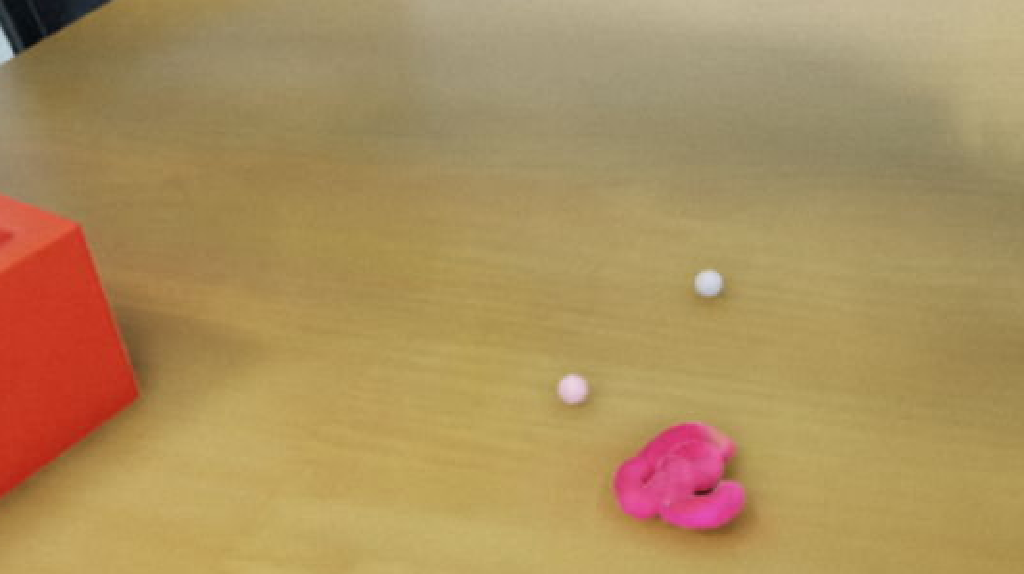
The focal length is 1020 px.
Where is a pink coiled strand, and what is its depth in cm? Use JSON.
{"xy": [700, 457], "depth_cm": 22.7}
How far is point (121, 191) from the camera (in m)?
0.393
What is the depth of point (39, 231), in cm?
25.1
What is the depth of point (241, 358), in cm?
29.2
